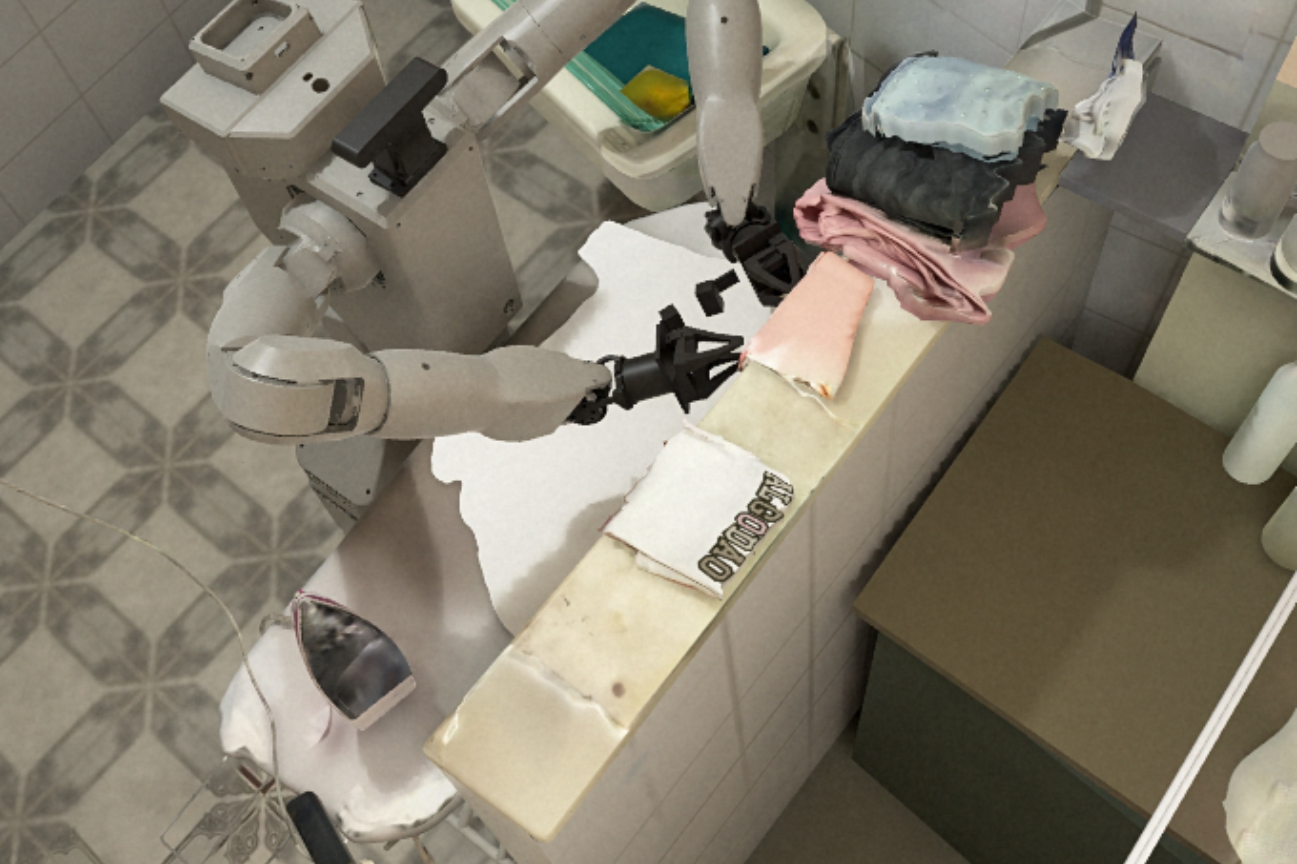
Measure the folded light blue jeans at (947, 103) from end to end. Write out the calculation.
Real span ~ 18.2 cm
Opposite edges: (881, 87), (1037, 125)
Span in the image = sqrt((1037 - 881)**2 + (125 - 87)**2) = 161 px
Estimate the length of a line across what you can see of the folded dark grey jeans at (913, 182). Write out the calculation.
Real span ~ 23.9 cm
Opposite edges: (826, 182), (1033, 182)
Span in the image = 1033 - 826 = 207 px
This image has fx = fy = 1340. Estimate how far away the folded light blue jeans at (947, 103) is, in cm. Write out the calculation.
Distance = focal length * real span / span in the image = 1340 * 18.2 / 161 = 151.5 cm
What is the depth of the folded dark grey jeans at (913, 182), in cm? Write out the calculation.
Distance = focal length * real span / span in the image = 1340 * 23.9 / 207 = 154.7 cm
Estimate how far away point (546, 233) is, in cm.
328.1
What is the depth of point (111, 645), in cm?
291.3
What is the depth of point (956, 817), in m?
2.305
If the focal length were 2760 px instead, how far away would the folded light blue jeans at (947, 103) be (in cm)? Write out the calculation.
Distance = focal length * real span / span in the image = 2760 * 18.2 / 161 = 312.0 cm
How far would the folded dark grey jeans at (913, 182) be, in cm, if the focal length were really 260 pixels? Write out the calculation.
Distance = focal length * real span / span in the image = 260 * 23.9 / 207 = 30.0 cm
